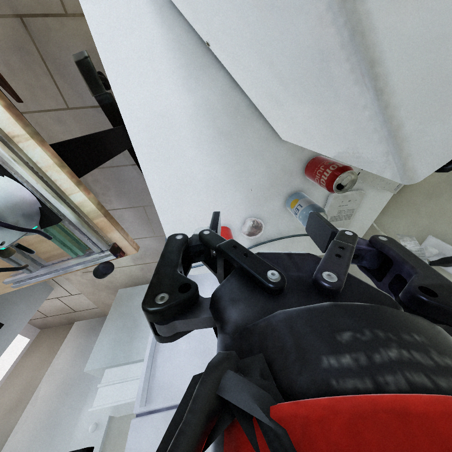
Left or right: where is the red can seen at [329, 172] relative to the jaws?
=> right
how to center the jaws on point [344, 150]? left or right, up or down, how much
=> right by 10.6 cm, up by 5.7 cm
Check the distance from my fingertips to point [262, 183].
=> 32.5 cm
What's the range from the camera to the red can seen at [329, 172]?
=> 37.0 cm
Along the gripper's forward direction, how far do the fingertips have left to point [344, 150]?
=> 6.5 cm
Give the depth of point [268, 35] relative to the camera.
=> 14.2 cm
